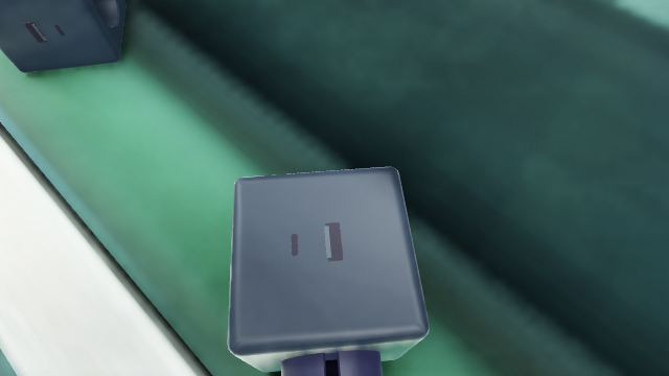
Seen from the camera, the spot at (216,251) lies at a depth of 0.181 m.
The actual distance between the spot at (216,251) and the black cube near (338,244) is close to 0.082 m.
From the lens, the black cube near (338,244) is about 0.121 m away.
The camera's distance to the spot at (259,300) comes out to 0.113 m.
From the viewpoint of this photo, the spot at (417,248) is 0.183 m away.
The camera is separated from the spot at (17,361) by 0.153 m.
The distance separating the spot at (254,351) and the spot at (17,361) is roughly 0.113 m.
Checking the spot at (254,351) against the spot at (463,75), the one with less depth is the spot at (254,351).
